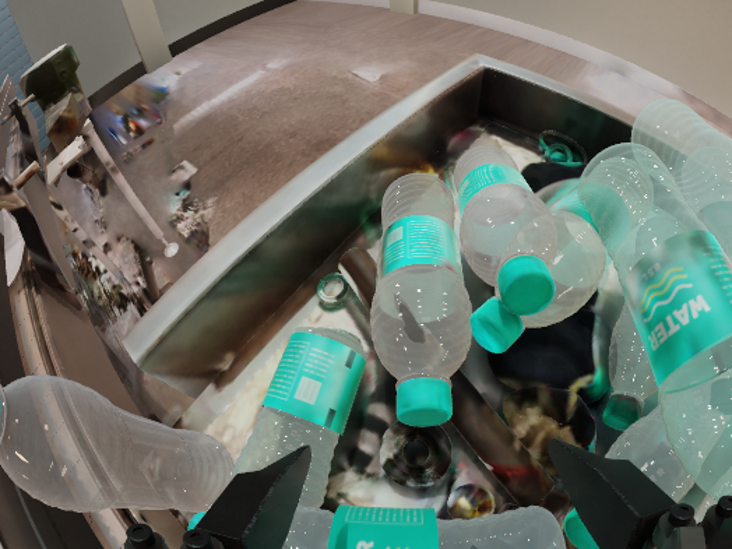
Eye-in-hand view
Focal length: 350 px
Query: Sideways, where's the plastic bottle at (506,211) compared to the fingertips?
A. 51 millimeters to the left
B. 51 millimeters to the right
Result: B. 51 millimeters to the right
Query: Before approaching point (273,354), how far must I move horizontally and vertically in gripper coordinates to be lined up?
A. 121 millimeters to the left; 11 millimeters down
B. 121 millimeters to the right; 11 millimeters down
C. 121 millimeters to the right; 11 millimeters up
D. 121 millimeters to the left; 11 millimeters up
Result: A. 121 millimeters to the left; 11 millimeters down
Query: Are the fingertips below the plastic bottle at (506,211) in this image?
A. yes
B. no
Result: A. yes
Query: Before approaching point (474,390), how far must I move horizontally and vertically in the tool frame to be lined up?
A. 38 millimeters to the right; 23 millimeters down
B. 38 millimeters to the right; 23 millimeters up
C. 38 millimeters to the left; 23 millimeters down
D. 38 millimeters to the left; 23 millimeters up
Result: A. 38 millimeters to the right; 23 millimeters down
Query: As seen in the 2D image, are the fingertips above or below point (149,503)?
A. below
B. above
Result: B. above
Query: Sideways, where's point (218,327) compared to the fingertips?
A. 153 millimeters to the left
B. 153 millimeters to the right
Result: A. 153 millimeters to the left
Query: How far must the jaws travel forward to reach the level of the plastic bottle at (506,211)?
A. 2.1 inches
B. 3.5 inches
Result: B. 3.5 inches
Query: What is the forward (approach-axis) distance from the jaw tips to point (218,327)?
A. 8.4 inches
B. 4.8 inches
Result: B. 4.8 inches
